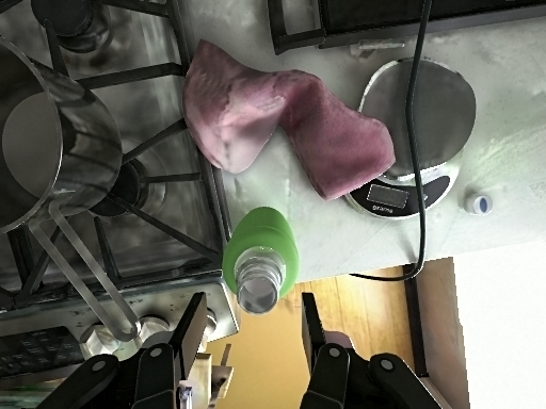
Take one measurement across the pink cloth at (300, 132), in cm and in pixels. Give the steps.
Actual size ≈ 25.4 cm
Edges: (181, 94), (394, 162)
Apparent size = √((394 − 181)² + (162 − 94)²) = 224 px
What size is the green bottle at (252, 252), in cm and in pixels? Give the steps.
Actual size ≈ 6.6 cm
Edges: (232, 233), (290, 288)
Apparent size = √((290 − 232)² + (288 − 233)²) = 80 px
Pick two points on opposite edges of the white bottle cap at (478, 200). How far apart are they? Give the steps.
Actual size ≈ 2.9 cm
Edges: (478, 193), (478, 214)
Apparent size = 214 − 193 = 21 px
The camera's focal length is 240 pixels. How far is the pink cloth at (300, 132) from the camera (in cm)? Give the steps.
Depth = focal length × actual size / apparent size = 240 × 25.4 / 224 = 27.2 cm
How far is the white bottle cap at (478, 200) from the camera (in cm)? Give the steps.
Depth = focal length × actual size / apparent size = 240 × 2.9 / 21 = 33.1 cm
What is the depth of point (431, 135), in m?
0.308
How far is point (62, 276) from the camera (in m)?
0.376
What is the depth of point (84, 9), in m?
0.304
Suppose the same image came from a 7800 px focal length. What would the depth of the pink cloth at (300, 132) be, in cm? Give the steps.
Depth = focal length × actual size / apparent size = 7800 × 25.4 / 224 = 884.5 cm
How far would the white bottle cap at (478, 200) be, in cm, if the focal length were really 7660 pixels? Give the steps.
Depth = focal length × actual size / apparent size = 7660 × 2.9 / 21 = 1057.8 cm
